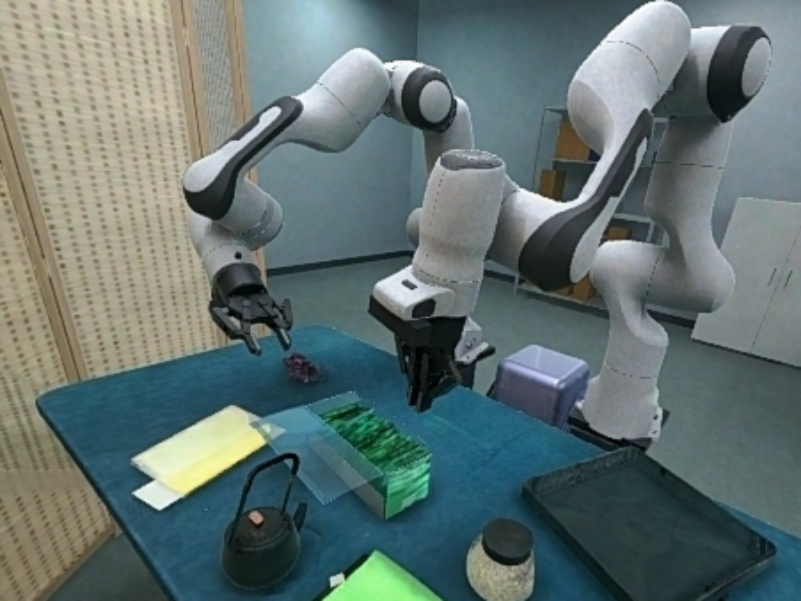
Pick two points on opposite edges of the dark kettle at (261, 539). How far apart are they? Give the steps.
Real size: about 16.4 cm
Edge pixels: (253, 588), (277, 455)
Size in pixels = sqrt((277 - 253)^2 + (588 - 455)^2) = 135 px
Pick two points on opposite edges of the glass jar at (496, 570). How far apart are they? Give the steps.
Real size: about 8.4 cm
Edge pixels: (467, 561), (532, 583)
Size in pixels = sqrt((532 - 467)^2 + (583 - 561)^2) = 69 px
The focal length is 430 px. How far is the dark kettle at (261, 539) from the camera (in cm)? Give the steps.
Distance = focal length * real size / size in pixels = 430 * 16.4 / 135 = 52.2 cm
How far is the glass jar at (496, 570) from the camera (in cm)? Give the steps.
Distance = focal length * real size / size in pixels = 430 * 8.4 / 69 = 52.3 cm
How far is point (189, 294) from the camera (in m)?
1.49
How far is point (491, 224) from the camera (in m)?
0.48
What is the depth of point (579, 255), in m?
0.48
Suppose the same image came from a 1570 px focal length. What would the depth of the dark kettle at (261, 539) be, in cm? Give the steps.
Distance = focal length * real size / size in pixels = 1570 * 16.4 / 135 = 190.7 cm
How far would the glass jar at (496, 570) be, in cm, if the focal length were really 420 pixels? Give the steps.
Distance = focal length * real size / size in pixels = 420 * 8.4 / 69 = 51.1 cm
